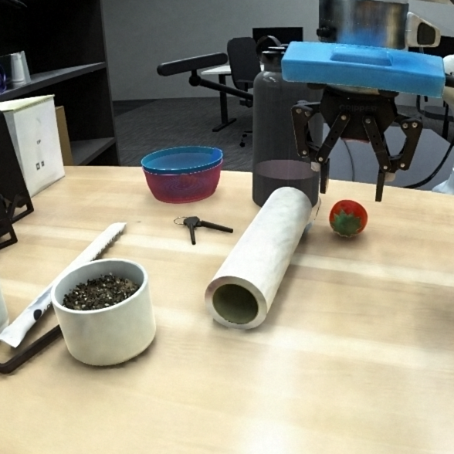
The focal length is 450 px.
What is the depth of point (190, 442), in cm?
27.8
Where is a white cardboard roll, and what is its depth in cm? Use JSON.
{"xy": [260, 253], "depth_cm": 38.1}
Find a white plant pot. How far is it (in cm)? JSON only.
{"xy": [83, 306], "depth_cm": 33.5}
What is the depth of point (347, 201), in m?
0.502
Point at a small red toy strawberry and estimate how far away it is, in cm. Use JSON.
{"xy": [342, 223], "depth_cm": 49.8}
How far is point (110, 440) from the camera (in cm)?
27.6
